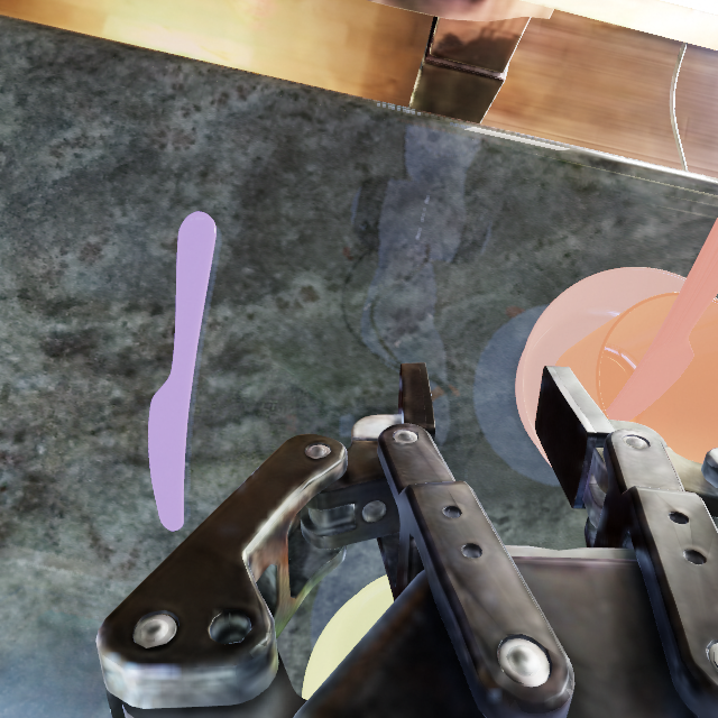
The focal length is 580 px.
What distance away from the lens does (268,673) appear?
7.8 centimetres

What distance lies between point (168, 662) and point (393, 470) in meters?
0.051

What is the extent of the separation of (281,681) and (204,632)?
0.013m

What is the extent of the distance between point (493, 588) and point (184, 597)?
0.043 meters

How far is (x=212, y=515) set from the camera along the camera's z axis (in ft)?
0.323

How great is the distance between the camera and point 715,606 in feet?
0.253

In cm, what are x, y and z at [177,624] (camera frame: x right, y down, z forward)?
(-2.5, 3.6, 7.9)

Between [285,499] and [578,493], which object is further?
[578,493]

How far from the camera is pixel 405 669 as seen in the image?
0.246 ft

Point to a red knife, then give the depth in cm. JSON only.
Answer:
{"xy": [654, 369], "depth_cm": 27.7}

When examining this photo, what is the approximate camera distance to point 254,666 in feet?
0.246

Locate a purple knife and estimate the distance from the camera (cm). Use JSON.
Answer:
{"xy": [194, 255], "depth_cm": 32.1}

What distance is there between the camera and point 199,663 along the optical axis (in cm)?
7.3

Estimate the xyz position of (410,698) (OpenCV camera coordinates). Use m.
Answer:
(0.006, 0.042, 0.071)

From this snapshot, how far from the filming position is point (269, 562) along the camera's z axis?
0.098m

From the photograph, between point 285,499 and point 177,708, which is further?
point 285,499

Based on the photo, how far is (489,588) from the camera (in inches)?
3.10

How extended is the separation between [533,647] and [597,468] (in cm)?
6.6

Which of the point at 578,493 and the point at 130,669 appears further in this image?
the point at 578,493
